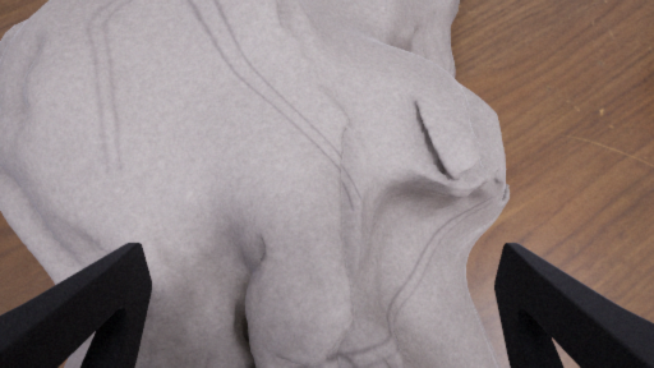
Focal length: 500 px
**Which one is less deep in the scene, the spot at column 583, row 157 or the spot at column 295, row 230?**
The closer one is the spot at column 295, row 230.

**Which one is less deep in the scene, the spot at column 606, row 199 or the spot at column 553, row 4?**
The closer one is the spot at column 606, row 199.

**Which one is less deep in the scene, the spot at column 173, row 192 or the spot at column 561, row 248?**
The closer one is the spot at column 173, row 192.

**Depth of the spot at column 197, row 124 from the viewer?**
Somewhere near 187 millimeters.

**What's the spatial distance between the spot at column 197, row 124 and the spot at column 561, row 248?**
I'd say 236 millimeters.

